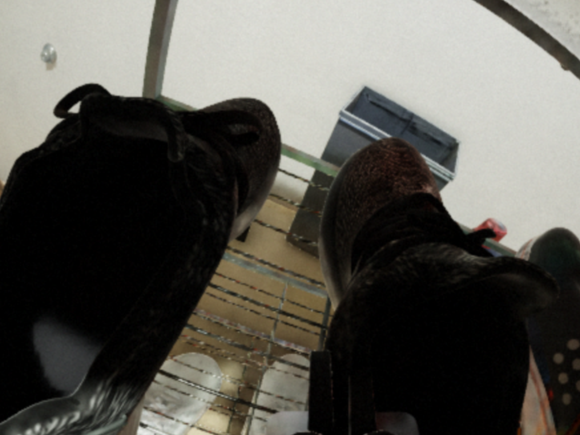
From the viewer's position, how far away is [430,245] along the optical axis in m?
0.13

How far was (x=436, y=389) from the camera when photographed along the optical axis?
0.17m

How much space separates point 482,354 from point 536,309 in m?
0.07

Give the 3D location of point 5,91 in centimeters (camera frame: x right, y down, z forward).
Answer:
(-102.9, -44.3, 93.5)

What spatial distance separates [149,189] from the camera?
22.2 cm

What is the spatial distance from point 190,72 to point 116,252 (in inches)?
25.37

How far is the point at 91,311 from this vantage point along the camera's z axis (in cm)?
15.6

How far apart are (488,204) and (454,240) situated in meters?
0.70

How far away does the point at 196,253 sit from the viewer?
0.12 metres

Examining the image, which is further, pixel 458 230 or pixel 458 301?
pixel 458 301

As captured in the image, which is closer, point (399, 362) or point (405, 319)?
point (399, 362)

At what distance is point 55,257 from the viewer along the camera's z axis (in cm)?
16.1

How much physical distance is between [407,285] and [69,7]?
3.243 ft

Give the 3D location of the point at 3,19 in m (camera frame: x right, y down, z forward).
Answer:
(-0.913, -0.604, 0.733)

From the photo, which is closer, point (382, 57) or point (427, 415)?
point (427, 415)

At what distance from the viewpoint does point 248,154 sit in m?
0.22

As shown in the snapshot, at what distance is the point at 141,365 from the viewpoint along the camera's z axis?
9.7 cm

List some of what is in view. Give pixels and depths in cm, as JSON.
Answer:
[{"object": "dark shoe", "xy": [107, 246], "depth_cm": 18.4}]
